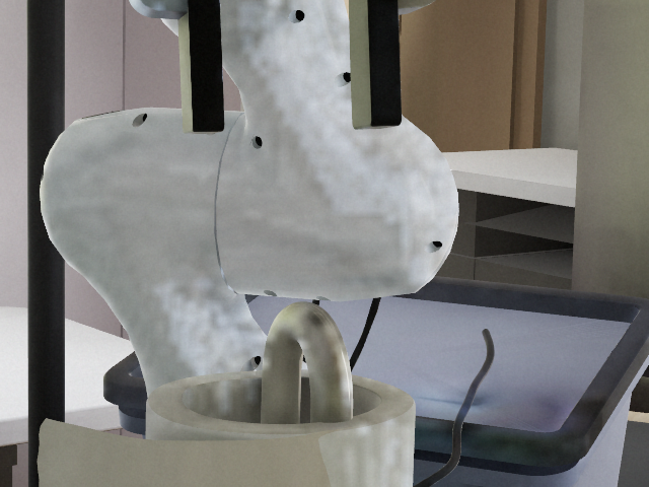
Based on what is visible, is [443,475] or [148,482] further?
[443,475]

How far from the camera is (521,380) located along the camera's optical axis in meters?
1.25

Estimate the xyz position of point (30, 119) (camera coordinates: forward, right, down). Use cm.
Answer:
(133.9, -23.4, -9.9)

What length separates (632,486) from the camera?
171.8 centimetres

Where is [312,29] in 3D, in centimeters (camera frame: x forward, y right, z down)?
(94.4, -0.7, -12.0)

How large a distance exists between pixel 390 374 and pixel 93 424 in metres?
1.08

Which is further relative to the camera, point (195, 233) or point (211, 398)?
point (195, 233)

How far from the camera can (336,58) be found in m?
0.95

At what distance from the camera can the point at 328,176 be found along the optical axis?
940 mm

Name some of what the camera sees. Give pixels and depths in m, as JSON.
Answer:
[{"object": "kitchen paper holder", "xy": [299, 330], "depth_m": 0.355}]

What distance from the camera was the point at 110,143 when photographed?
98.9cm

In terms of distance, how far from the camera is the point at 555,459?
1.11m

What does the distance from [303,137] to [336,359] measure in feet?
1.95

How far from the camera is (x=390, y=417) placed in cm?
35.1

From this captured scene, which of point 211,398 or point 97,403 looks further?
point 97,403

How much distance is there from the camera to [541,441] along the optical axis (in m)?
1.11

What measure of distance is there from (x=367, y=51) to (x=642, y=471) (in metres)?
1.46

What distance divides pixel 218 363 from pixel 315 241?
0.10 meters
